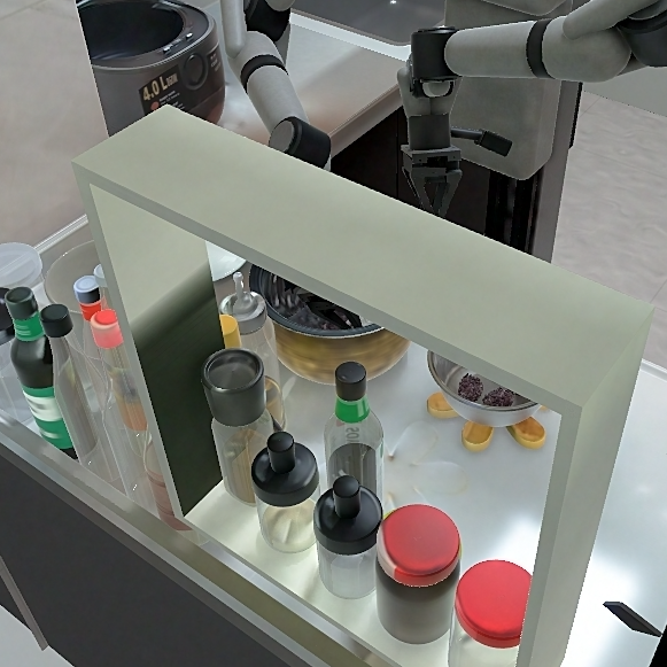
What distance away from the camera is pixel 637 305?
519mm

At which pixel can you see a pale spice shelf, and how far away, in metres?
[596,341], 0.500 metres

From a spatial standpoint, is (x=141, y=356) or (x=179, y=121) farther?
(x=141, y=356)

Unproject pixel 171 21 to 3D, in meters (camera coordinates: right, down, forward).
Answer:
(-0.302, -0.584, 1.695)

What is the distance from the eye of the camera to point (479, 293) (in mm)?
533

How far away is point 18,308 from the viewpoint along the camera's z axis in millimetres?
1005

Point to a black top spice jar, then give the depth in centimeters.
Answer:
(339,536), 79.1 centimeters

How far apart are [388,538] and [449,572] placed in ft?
0.188

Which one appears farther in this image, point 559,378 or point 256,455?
point 256,455

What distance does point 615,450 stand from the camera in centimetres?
60.3

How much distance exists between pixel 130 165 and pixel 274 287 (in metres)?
0.647

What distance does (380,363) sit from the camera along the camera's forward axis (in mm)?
1183

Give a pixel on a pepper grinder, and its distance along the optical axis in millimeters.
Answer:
[240,406], 827 millimeters

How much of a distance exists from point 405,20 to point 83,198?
1985 millimetres

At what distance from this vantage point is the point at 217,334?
2.807 ft

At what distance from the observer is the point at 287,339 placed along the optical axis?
1.169 metres

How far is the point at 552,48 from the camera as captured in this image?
939 mm

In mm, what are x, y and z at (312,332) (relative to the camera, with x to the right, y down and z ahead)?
(-25, -2, 1124)

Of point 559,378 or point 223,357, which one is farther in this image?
point 223,357

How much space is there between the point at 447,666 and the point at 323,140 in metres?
0.640
